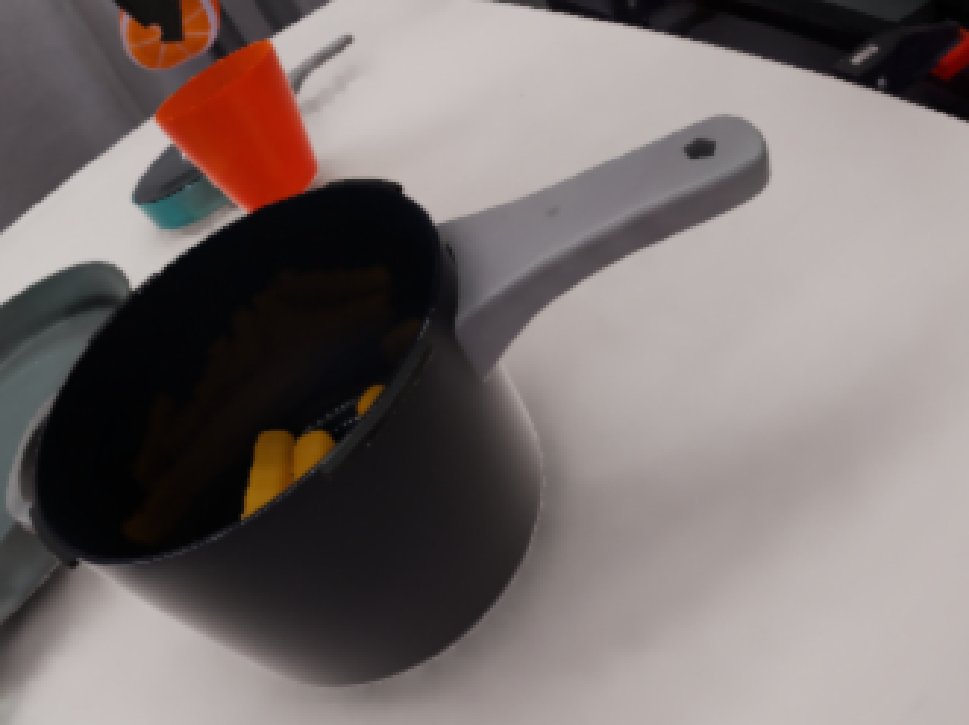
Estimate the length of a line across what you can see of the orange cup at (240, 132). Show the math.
Real size ≈ 6.6 cm
Opposite edges: (188, 155), (299, 108)
Apparent size = √((299 - 188)² + (155 - 108)²) = 121 px
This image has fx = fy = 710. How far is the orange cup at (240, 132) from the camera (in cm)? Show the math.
Depth = focal length × real size / apparent size = 710 × 6.6 / 121 = 38.7 cm
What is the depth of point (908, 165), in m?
0.206
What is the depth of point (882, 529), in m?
0.132
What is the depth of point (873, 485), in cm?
14.1
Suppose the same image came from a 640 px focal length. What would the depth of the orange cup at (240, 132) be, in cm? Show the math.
Depth = focal length × real size / apparent size = 640 × 6.6 / 121 = 34.9 cm
